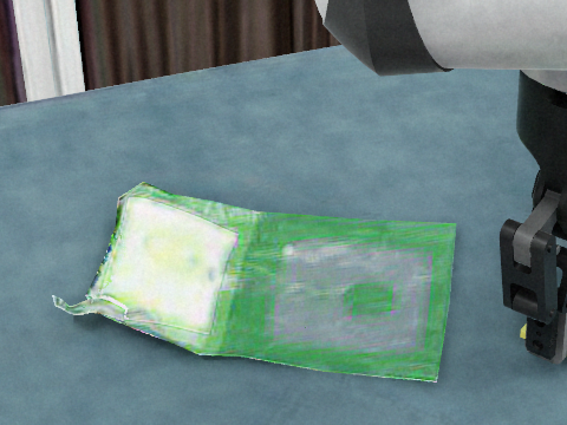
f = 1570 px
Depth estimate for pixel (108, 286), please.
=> About 87.7 centimetres
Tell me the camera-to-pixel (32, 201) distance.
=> About 96.8 centimetres
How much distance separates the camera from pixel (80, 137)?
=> About 102.2 centimetres
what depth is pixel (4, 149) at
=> About 101.4 centimetres
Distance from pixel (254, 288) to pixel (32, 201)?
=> About 17.0 centimetres
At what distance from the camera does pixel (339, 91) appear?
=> About 105.7 centimetres
